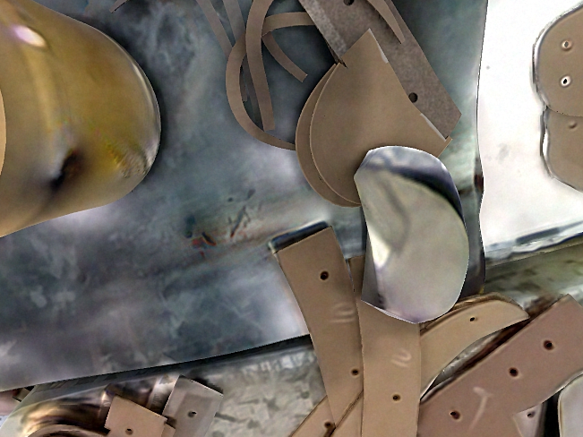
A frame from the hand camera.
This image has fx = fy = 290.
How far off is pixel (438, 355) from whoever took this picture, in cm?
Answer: That's 17.7 cm.
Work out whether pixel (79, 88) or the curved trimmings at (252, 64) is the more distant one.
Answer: It would be the curved trimmings at (252, 64).
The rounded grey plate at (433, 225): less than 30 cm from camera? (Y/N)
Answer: Y
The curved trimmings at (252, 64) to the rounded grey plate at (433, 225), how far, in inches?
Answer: They're about 4.4 in apart.
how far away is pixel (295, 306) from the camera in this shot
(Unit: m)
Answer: Roughly 0.173 m from the viewpoint.
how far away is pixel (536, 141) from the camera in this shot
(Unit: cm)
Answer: About 17.9 cm.
